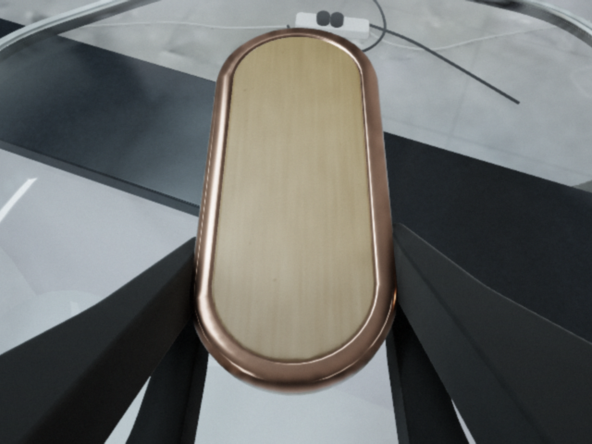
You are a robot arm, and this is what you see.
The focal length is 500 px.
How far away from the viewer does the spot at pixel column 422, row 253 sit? Roughly 7.4 centimeters
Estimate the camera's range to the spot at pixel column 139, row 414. Roughly 8.2 centimeters
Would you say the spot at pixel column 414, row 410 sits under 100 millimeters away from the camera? Yep
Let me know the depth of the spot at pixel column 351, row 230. Roughly 8.5 centimeters
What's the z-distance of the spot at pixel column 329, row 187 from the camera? Roughly 9.0 centimeters
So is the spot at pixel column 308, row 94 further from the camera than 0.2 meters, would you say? Nope
